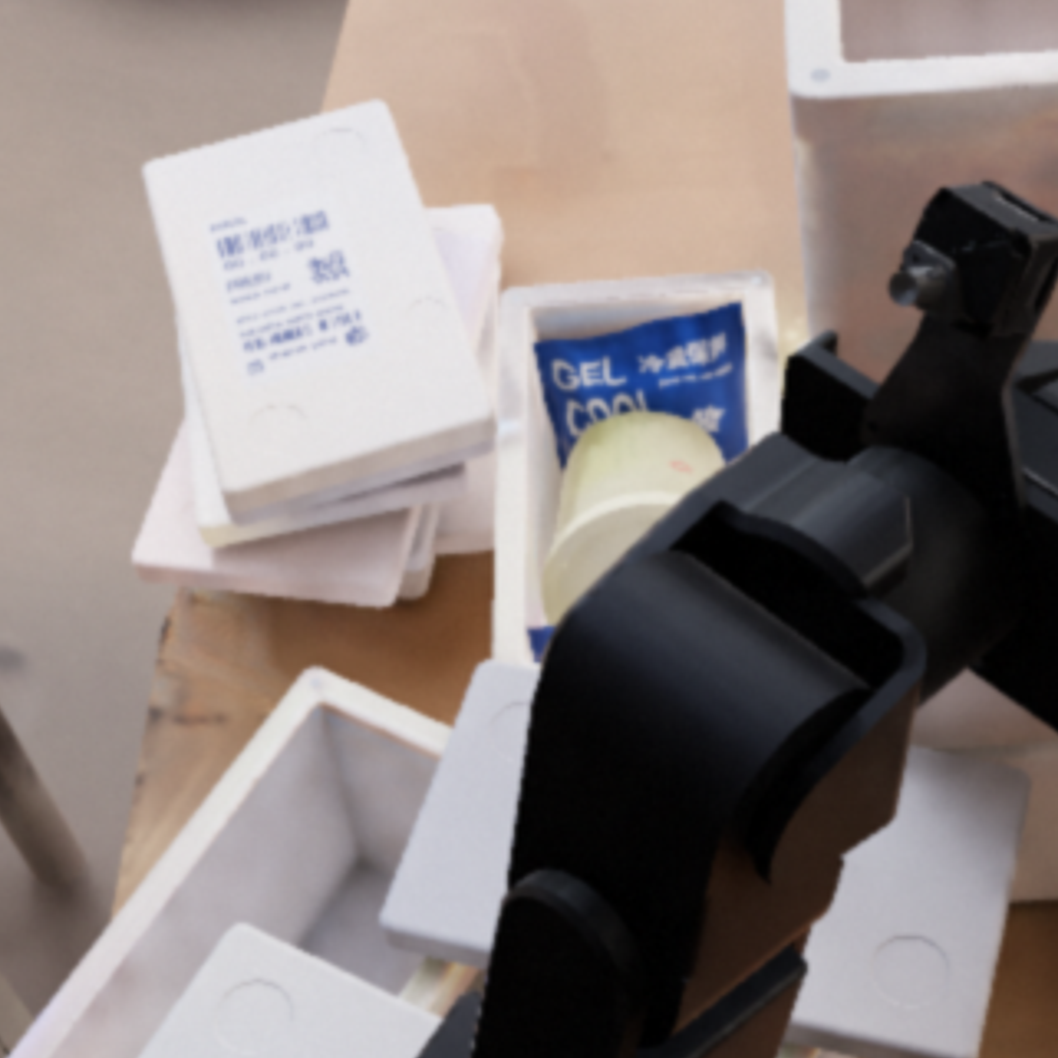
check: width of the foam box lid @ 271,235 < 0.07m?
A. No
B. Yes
A
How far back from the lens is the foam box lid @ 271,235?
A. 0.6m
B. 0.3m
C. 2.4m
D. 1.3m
D
